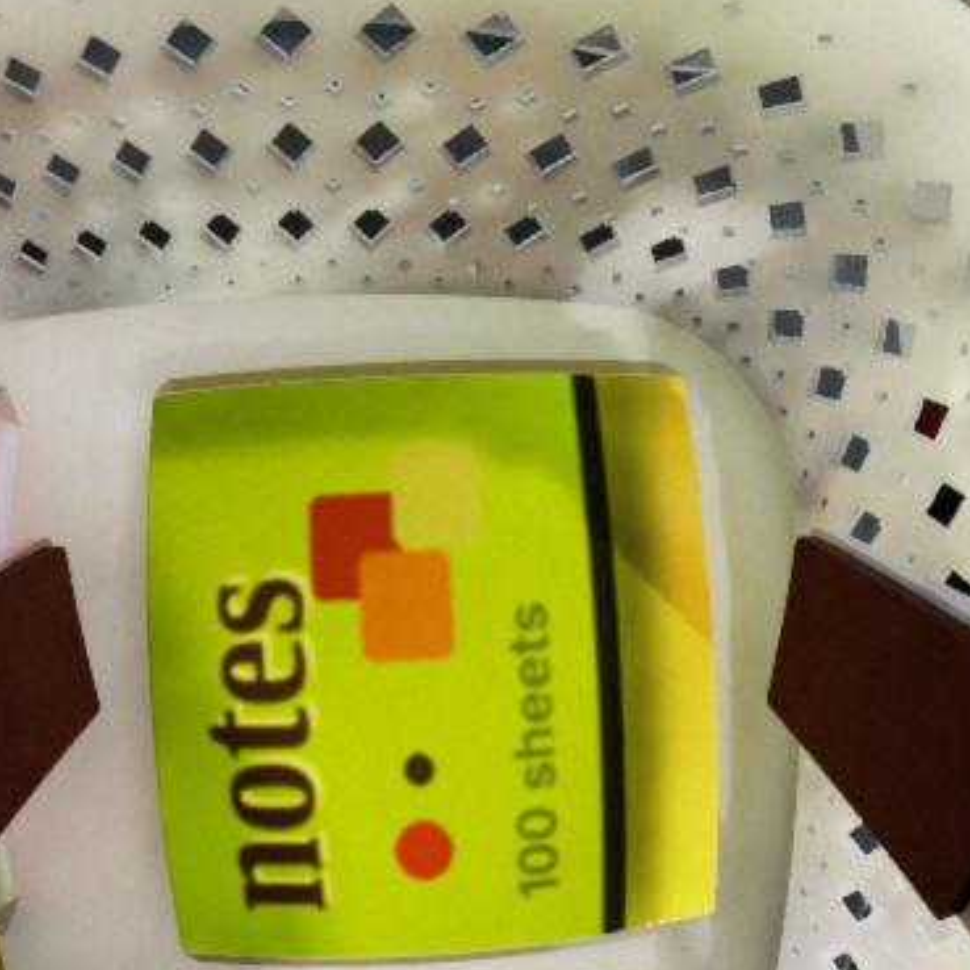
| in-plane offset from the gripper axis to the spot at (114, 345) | 5.5 centimetres to the left and 3.6 centimetres up. |
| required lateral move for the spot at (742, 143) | Right. |
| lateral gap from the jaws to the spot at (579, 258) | 2.3 centimetres to the right. |
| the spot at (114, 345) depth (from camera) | 9.6 centimetres. |
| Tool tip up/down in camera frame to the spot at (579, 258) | Up. |
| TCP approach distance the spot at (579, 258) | 3.4 centimetres. |
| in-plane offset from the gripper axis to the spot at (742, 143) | 4.1 centimetres to the right and 6.2 centimetres up. |
